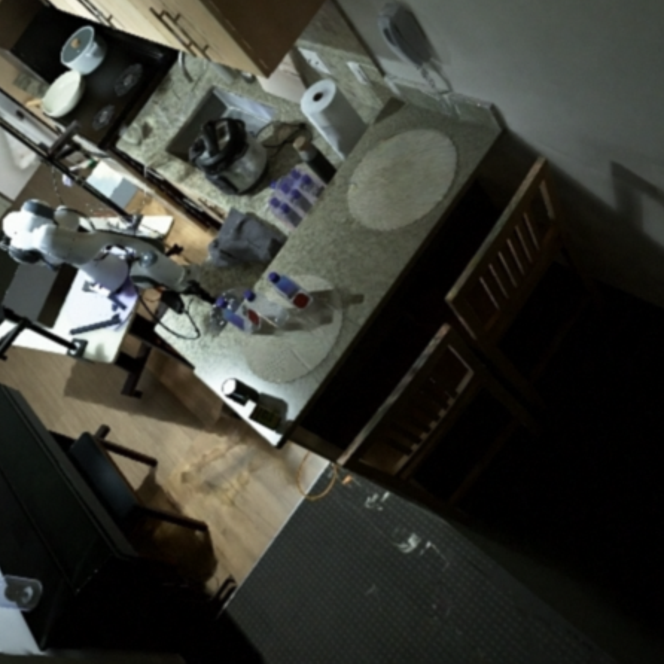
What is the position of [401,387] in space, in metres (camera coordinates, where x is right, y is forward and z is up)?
(0.182, 1.846, -0.147)

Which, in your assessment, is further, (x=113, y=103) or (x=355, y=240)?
(x=113, y=103)

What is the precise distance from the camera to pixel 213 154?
2.671 meters

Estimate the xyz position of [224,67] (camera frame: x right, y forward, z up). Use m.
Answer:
(-0.483, 3.175, 1.184)

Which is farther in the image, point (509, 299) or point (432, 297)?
point (432, 297)

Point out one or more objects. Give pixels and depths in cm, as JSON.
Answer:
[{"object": "tall chair", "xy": [498, 276], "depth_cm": 203.1}, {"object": "white paper towel roll", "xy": [332, 106], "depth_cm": 238.9}, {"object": "round woven mat", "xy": [408, 157], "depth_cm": 230.9}, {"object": "cabinet door", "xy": [210, 33], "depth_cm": 204.6}, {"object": "grey towel", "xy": [243, 246], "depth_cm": 262.9}]

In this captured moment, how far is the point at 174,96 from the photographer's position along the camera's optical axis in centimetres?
346.6

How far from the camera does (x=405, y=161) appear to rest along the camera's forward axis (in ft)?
7.573

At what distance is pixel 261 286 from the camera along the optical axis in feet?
7.972

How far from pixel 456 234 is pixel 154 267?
3.478 ft

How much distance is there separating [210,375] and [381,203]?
81.0 centimetres

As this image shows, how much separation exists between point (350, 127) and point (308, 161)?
187 mm

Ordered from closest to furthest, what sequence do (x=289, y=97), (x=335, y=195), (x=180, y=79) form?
1. (x=335, y=195)
2. (x=289, y=97)
3. (x=180, y=79)

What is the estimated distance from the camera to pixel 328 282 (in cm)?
227.0

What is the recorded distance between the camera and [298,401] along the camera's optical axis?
7.021ft

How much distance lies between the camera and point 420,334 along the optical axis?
242.7cm

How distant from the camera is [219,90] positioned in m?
3.319

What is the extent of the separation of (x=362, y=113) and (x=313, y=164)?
350 millimetres
